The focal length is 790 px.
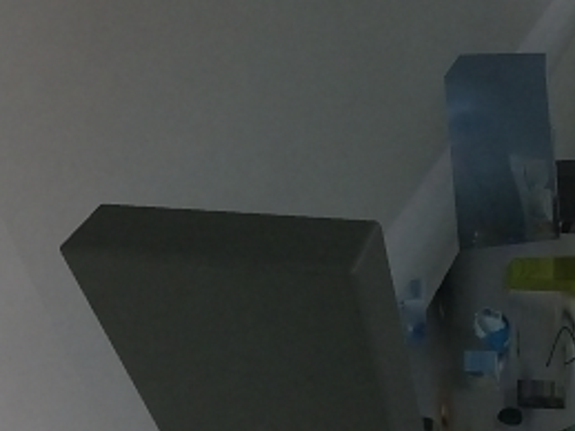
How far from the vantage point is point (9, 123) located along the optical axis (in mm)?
765

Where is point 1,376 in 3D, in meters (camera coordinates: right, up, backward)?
(-0.245, -0.147, -0.770)

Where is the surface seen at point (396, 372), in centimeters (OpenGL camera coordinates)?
(4.9, -7.1, -34.9)

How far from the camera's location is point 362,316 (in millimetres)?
313

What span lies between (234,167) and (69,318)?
31.0 centimetres

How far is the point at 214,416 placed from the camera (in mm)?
397

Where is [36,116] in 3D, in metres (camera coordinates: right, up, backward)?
(-0.212, 0.083, -0.788)

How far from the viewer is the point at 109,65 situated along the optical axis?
861 millimetres

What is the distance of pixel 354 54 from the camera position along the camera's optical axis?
1.326 meters

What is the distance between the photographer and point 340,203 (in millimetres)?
1325

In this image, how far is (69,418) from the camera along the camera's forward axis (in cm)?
84.2

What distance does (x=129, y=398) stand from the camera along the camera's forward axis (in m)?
0.915

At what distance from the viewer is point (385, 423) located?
1.147 feet
